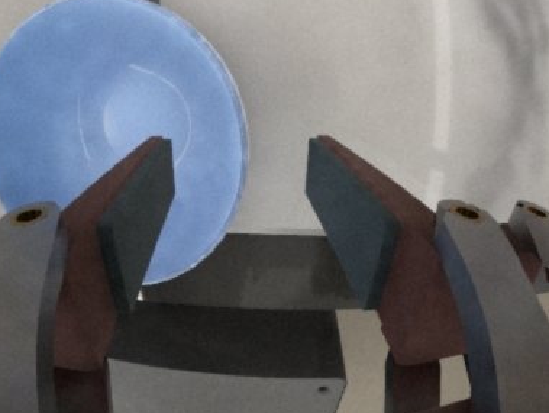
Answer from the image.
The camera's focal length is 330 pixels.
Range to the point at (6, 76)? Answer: roughly 12.2 centimeters
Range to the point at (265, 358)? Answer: roughly 28.0 centimeters
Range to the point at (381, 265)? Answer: roughly 5.6 centimeters
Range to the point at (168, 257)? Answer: roughly 17.2 centimeters
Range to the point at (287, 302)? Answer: roughly 26.0 centimeters
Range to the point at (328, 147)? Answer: roughly 9.5 centimeters
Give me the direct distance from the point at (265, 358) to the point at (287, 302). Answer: roughly 6.7 centimeters
